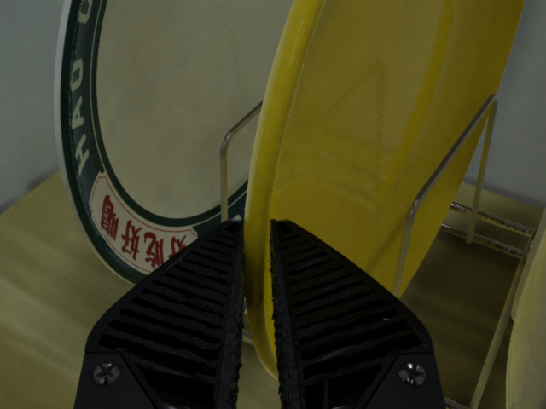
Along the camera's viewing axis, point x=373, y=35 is 7.8in out.
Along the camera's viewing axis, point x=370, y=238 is 10.5in out.
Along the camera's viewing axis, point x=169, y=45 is 9.5in out.
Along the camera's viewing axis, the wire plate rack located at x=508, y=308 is 8.3in out.
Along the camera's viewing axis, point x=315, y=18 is 5.0in out.
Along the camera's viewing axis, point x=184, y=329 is 4.9in out.
